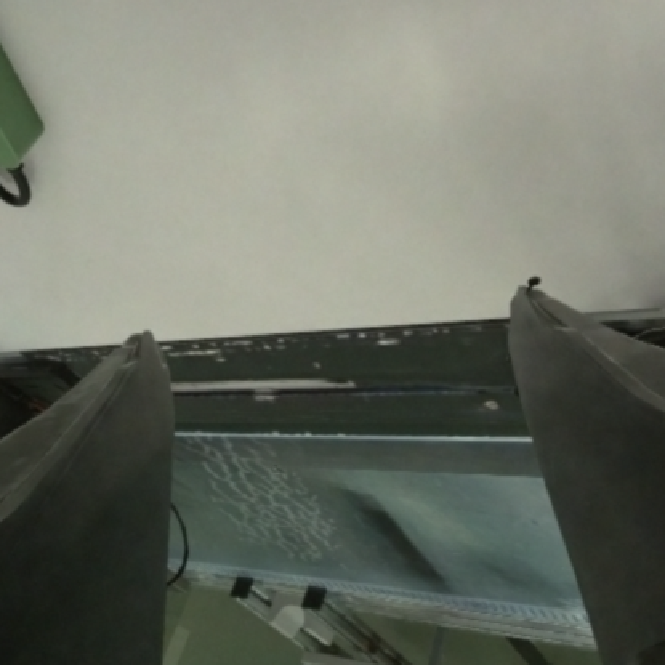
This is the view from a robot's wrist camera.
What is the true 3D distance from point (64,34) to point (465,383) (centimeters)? 31.7 centimeters.
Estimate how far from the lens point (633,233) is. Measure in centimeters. 38.0 centimeters.
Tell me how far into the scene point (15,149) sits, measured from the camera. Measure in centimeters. 43.3 centimeters.
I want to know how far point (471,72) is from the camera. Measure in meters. 0.339 meters.
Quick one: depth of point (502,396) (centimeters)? 51.5 centimeters.
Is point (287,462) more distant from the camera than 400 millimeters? Yep.
